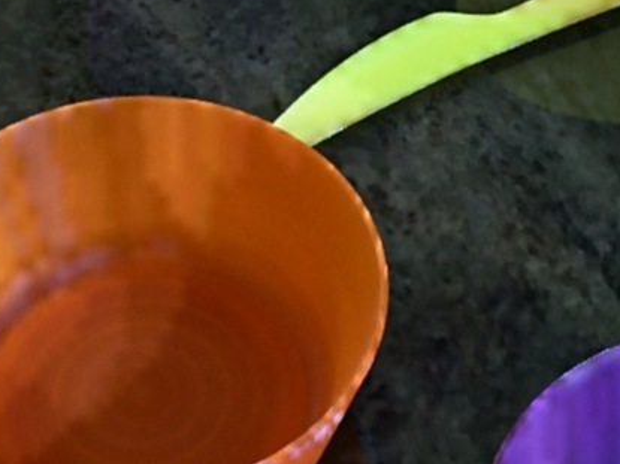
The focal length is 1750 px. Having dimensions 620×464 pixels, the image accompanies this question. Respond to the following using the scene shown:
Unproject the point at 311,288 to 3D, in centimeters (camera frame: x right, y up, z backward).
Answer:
(0.0, -1.4, -44.7)

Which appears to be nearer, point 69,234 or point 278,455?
point 278,455

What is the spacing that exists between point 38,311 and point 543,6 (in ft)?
0.587

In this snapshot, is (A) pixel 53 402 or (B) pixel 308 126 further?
(B) pixel 308 126

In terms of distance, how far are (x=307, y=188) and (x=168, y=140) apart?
40 mm

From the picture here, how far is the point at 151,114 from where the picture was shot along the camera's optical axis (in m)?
0.445

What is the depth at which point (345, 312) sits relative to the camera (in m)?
0.429

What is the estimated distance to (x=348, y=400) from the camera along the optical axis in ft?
1.262

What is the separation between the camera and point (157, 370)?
44.4cm

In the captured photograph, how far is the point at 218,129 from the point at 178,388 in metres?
0.066

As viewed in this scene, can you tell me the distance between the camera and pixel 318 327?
0.446 m

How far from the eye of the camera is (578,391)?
39.2 centimetres

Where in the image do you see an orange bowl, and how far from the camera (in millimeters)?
[166,242], 467 millimeters

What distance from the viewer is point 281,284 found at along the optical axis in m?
0.457

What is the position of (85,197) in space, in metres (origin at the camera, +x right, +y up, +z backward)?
(-0.059, 0.009, -0.456)

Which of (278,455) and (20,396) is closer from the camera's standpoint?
(278,455)

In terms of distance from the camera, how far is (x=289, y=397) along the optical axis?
44.0cm
